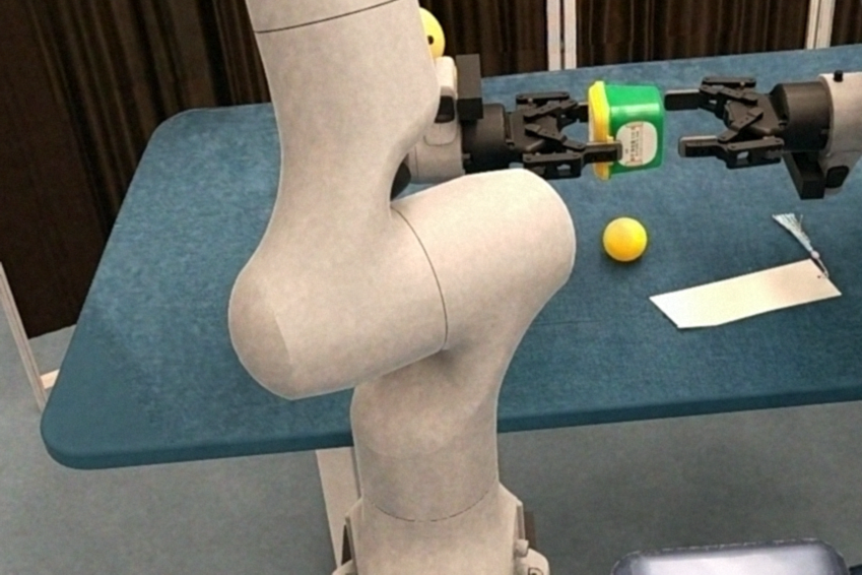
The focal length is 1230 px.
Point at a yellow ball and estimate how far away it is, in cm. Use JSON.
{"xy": [621, 247], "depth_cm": 141.0}
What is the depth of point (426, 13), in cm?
157.1
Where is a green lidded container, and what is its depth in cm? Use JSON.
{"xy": [633, 106], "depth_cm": 126.7}
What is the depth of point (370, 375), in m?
0.821
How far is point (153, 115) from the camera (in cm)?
214.2
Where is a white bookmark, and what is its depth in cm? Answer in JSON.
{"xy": [729, 299], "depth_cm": 137.6}
